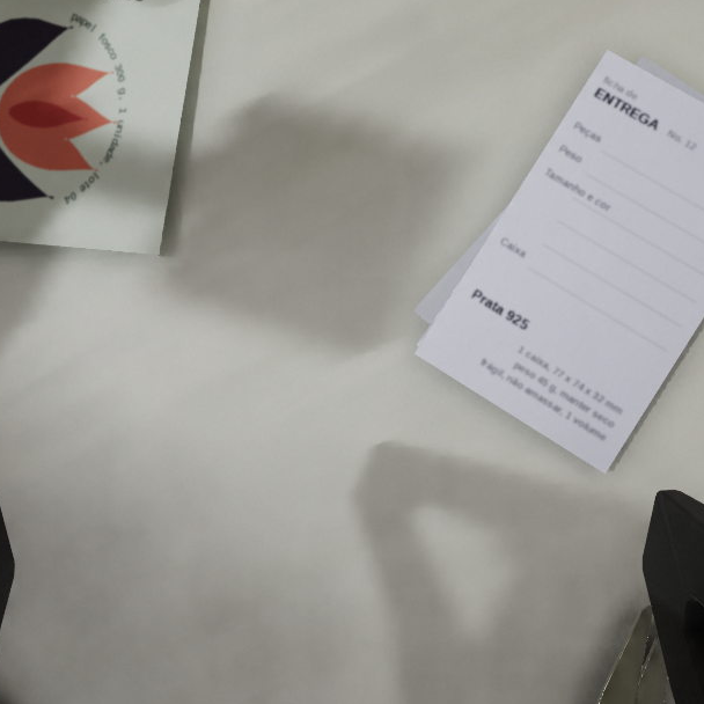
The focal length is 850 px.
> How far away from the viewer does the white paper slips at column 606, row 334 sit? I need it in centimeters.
18.1 centimeters
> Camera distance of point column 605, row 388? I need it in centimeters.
18.0 centimeters
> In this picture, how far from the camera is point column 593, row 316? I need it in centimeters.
18.1 centimeters
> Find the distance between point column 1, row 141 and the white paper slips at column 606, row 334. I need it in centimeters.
14.5 centimeters
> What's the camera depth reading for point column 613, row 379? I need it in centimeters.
18.0 centimeters
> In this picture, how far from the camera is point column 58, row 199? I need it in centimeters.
19.6 centimeters
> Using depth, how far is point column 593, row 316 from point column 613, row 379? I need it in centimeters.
1.4 centimeters
